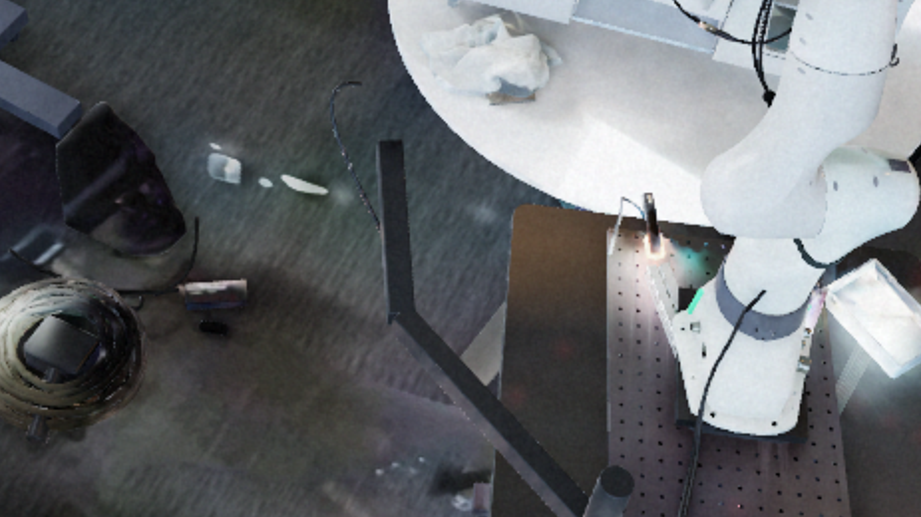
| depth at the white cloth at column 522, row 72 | 238 centimetres |
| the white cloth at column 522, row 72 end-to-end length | 23 centimetres |
